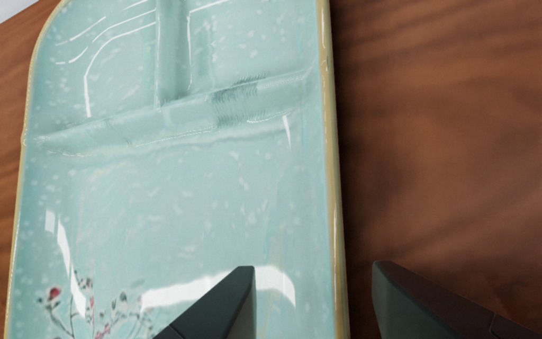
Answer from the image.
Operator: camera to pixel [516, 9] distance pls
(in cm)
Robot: 13.3
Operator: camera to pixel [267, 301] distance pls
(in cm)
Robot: 14.3
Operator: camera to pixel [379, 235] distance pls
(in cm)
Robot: 13.9
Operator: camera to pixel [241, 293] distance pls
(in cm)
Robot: 8.8
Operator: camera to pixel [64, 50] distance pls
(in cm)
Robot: 20.2
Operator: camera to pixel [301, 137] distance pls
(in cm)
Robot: 14.5
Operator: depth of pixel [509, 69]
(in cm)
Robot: 13.1
